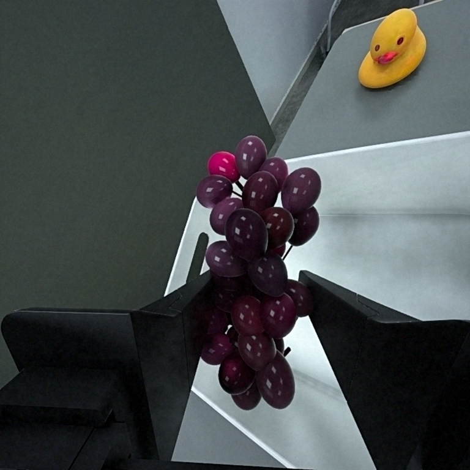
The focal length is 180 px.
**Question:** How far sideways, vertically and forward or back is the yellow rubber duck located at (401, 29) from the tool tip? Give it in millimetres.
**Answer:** 155 millimetres to the right / 208 millimetres up / 145 millimetres forward.

